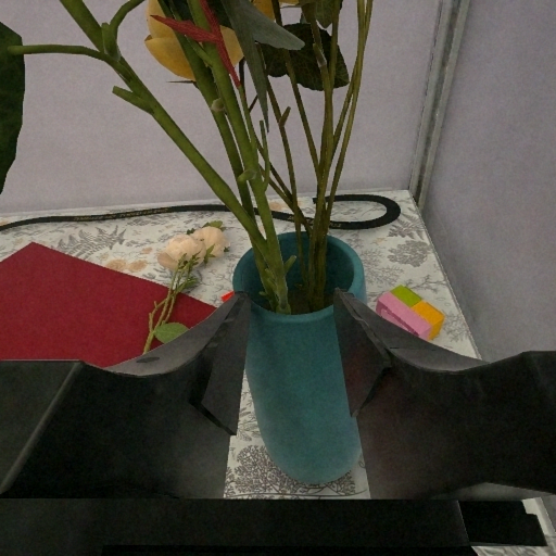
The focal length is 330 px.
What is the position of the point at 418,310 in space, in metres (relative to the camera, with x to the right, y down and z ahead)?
(0.159, 0.036, 0.372)

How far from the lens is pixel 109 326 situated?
447mm

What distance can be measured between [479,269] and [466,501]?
421 mm

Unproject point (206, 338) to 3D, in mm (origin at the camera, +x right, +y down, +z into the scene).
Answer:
(-20, 17, 91)

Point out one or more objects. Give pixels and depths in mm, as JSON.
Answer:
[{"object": "white flowers", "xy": [211, 247], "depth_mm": 498}, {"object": "yellow flowers", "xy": [306, 68], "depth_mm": 172}]

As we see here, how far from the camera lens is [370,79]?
515 millimetres

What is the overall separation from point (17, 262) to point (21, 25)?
0.370 metres

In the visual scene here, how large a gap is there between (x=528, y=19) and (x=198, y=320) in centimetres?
47.2

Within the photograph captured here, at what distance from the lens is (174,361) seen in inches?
2.79

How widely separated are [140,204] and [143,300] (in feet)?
1.029

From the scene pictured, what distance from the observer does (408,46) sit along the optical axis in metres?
0.481

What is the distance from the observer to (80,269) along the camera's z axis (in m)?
0.546

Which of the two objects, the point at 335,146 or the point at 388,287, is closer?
the point at 335,146

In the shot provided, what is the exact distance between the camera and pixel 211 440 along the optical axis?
0.093 metres

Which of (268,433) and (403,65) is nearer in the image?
(268,433)

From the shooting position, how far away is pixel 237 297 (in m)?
0.136

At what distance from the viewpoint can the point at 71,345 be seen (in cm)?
43.1

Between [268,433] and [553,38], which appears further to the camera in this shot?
[553,38]
